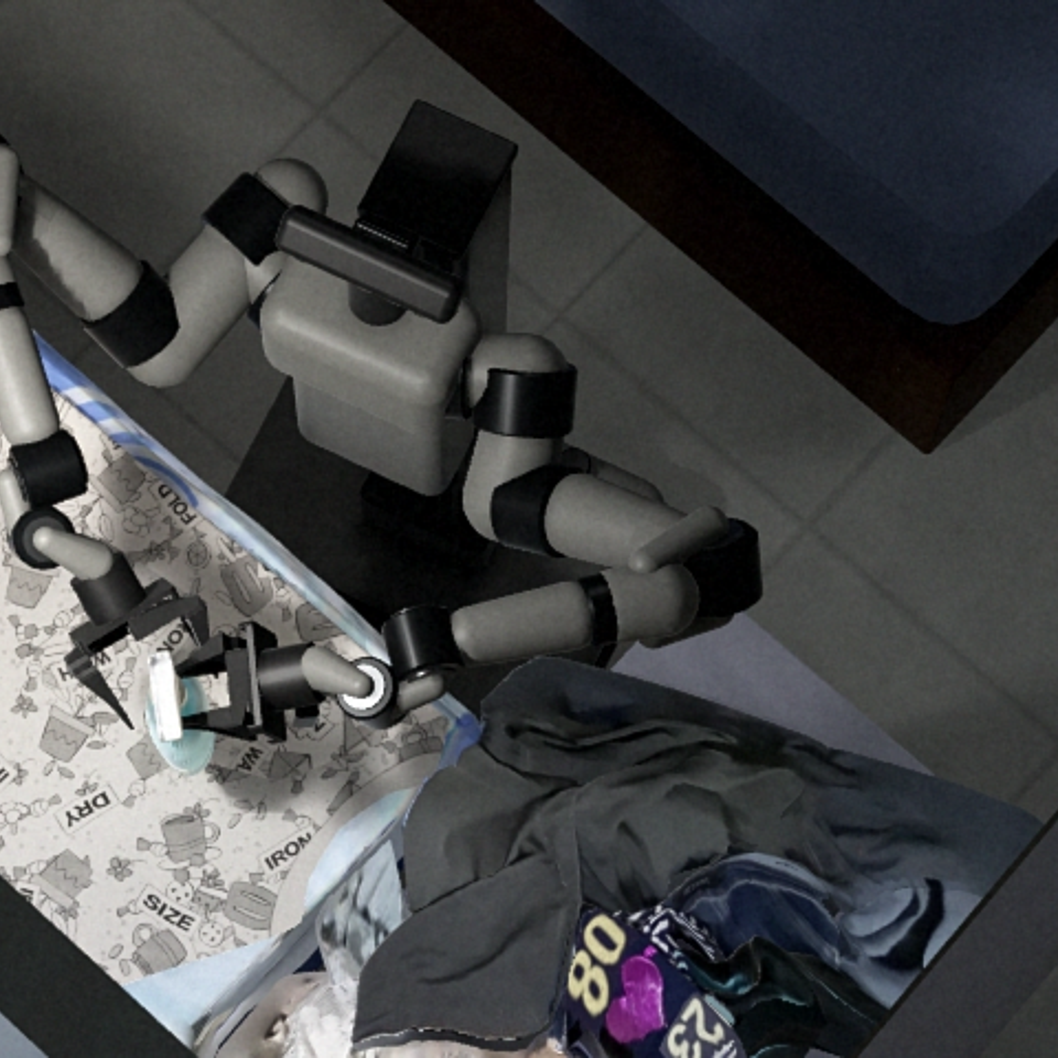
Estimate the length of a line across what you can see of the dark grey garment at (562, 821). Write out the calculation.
True span ≈ 47.1 cm
Opposite edges: (357, 1001), (703, 698)
Span in the image = √((703 − 357)² + (1001 − 698)²) = 460 px
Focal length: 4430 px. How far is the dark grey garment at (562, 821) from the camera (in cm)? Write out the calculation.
Depth = focal length × true span / span in the image = 4430 × 47.1 / 460 = 453.6 cm
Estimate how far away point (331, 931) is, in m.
4.258
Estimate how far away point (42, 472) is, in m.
3.998
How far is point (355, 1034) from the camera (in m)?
4.220
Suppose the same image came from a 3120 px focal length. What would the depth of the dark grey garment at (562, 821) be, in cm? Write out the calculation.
Depth = focal length × true span / span in the image = 3120 × 47.1 / 460 = 319.5 cm
